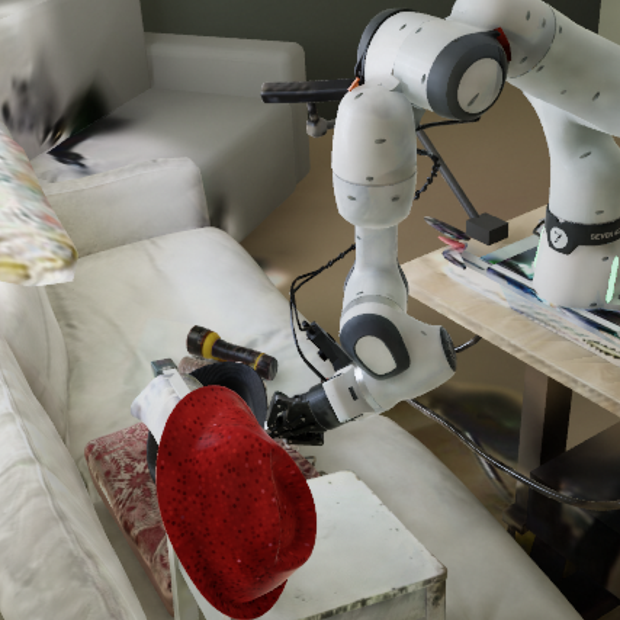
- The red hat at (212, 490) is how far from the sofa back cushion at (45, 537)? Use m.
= 0.30
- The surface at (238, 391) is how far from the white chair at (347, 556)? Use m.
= 0.50
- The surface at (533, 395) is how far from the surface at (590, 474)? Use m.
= 0.20
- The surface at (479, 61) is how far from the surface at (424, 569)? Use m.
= 0.63
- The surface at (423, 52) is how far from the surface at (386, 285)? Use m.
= 0.38
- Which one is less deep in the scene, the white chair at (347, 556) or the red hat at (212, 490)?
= red hat
